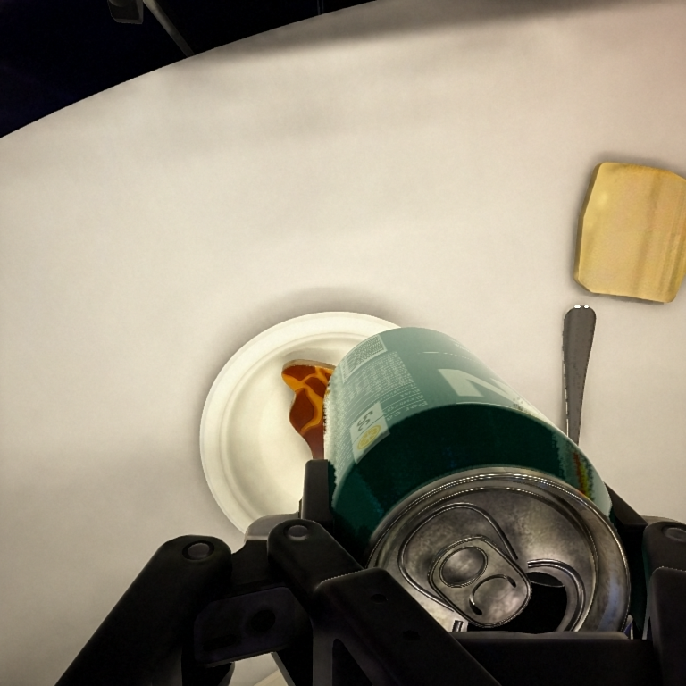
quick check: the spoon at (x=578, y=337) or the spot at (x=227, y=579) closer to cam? The spot at (x=227, y=579).
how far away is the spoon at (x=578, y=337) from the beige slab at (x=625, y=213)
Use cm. 7.2 centimeters.
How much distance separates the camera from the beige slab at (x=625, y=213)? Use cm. 31.6 centimeters.
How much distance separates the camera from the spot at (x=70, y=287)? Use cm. 32.2 centimeters.
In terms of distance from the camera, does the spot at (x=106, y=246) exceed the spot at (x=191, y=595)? Yes.
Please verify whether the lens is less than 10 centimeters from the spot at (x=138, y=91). No.
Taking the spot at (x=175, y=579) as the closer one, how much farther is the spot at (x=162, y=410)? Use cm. 24.0 centimeters.
